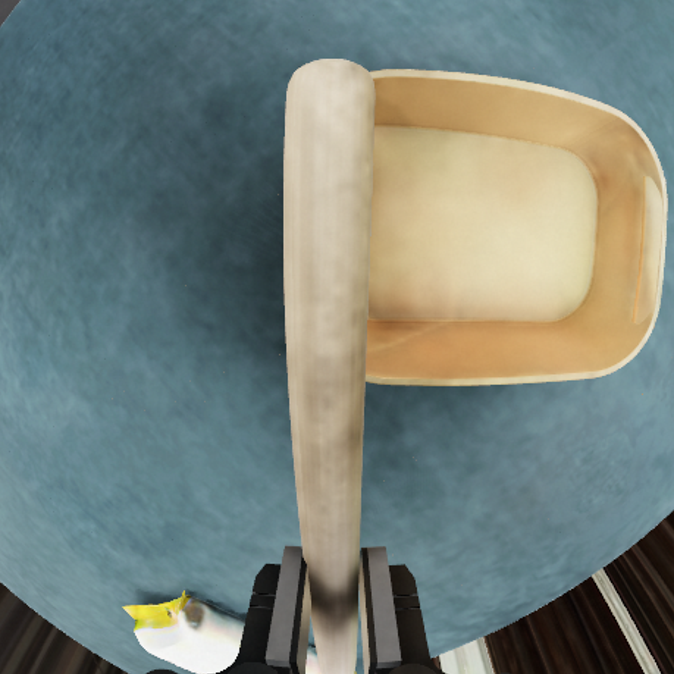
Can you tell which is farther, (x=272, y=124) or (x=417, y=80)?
(x=272, y=124)

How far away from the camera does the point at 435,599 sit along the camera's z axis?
0.27m

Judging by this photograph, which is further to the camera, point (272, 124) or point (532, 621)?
point (532, 621)

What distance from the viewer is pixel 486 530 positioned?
24.3 cm

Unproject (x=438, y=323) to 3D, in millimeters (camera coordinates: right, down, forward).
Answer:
(49, -6, 181)

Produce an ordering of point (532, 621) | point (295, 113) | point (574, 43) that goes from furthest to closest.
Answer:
1. point (532, 621)
2. point (574, 43)
3. point (295, 113)

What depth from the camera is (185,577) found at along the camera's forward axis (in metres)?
0.27

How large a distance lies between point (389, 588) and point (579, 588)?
775 millimetres

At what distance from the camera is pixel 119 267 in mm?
185

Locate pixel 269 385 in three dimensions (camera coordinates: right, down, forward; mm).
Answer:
(-37, 27, 205)

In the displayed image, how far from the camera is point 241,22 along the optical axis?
0.14 m

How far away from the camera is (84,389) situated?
21.0cm

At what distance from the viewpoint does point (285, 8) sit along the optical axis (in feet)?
0.46

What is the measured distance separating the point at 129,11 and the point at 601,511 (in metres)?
0.49

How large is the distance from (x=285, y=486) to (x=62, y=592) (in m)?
0.39

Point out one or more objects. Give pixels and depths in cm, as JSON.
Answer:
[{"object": "drumstick", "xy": [329, 407], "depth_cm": 6.7}]

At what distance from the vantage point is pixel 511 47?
14.3 centimetres

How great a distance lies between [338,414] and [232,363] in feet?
0.48
